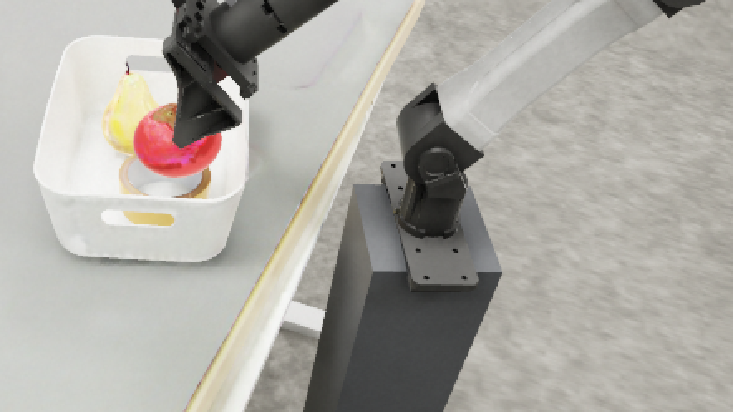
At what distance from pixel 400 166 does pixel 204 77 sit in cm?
33.5

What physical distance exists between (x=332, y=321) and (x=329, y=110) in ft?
0.88

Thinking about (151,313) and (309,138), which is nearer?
(151,313)

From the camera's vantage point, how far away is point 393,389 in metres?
1.05

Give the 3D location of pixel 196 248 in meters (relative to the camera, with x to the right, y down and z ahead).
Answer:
(-0.171, 0.042, 0.836)

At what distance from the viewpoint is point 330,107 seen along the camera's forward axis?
1105mm

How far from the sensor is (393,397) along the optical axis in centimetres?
105.9

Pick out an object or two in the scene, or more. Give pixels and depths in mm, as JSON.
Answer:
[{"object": "red persimmon", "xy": [184, 163], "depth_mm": 829}]

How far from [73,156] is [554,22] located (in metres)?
0.52

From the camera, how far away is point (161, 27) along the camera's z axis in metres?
1.18

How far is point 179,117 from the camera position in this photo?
2.594ft

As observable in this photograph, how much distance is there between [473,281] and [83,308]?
394 millimetres

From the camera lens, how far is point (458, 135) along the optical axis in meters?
0.84

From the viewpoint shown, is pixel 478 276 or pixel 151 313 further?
pixel 478 276

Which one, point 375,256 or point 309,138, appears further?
point 309,138

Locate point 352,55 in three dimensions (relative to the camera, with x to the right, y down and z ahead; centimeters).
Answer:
(-2.4, -20.5, 120.5)

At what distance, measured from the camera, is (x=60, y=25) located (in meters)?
1.15

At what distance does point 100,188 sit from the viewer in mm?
913
